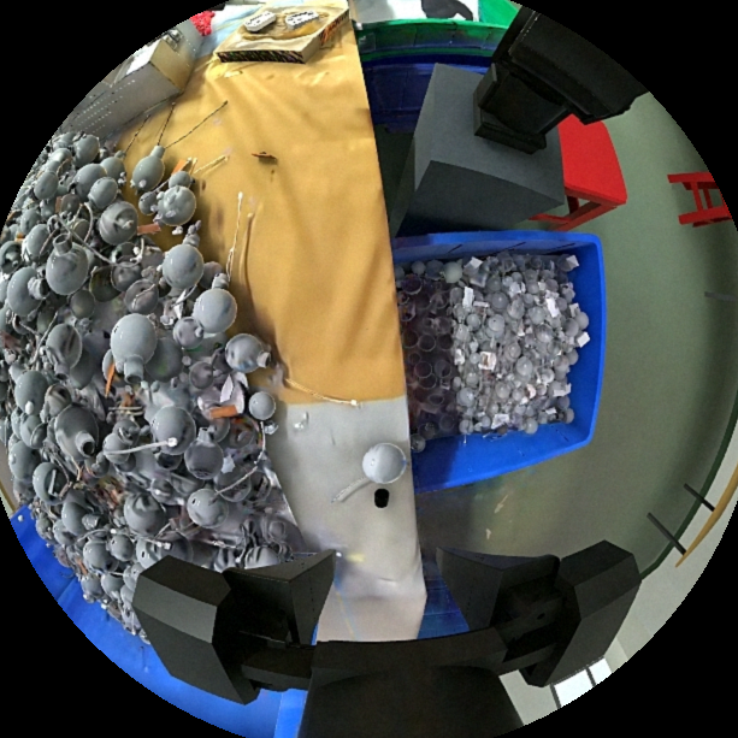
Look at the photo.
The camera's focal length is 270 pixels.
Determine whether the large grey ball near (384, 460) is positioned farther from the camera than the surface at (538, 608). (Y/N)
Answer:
Y
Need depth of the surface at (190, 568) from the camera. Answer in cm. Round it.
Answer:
approximately 6 centimetres
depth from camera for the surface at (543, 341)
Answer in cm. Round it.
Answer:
approximately 39 centimetres
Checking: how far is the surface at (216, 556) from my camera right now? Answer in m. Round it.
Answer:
approximately 0.19 metres
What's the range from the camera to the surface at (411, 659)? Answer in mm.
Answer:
approximately 37 millimetres
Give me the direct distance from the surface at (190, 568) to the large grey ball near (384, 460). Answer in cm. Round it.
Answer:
approximately 16 centimetres
